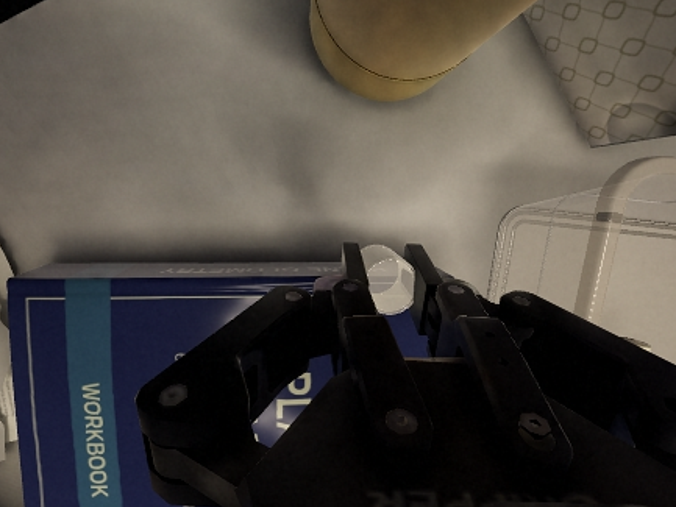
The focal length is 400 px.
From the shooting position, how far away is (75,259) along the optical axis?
0.240 m

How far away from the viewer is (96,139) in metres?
0.231

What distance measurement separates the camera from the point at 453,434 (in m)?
0.081

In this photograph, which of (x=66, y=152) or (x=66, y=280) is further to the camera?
(x=66, y=152)

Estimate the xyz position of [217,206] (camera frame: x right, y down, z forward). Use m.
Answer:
(-0.076, -0.029, 0.244)

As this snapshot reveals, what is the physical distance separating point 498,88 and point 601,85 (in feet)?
0.176

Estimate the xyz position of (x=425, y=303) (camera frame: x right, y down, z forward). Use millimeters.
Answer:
(30, 17, 140)

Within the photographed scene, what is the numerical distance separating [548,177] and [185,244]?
0.782 ft

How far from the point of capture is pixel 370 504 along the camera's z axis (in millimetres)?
67

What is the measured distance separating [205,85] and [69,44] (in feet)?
0.264

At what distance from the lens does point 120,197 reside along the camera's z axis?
237mm

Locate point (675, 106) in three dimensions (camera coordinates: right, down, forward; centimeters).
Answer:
(16.2, -7.1, 19.7)

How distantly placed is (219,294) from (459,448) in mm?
160

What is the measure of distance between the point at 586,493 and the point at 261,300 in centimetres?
8.5

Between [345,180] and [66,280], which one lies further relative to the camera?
[345,180]

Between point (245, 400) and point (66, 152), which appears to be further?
point (66, 152)

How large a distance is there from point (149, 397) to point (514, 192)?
9.75 inches

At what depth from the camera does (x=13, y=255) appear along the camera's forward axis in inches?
9.27

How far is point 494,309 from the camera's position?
0.131 metres

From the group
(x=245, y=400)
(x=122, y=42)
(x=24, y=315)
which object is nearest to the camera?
(x=245, y=400)

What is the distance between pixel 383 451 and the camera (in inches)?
2.82

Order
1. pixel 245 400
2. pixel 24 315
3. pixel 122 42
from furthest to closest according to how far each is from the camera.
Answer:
pixel 122 42 > pixel 24 315 > pixel 245 400

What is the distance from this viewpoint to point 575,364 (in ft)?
0.366
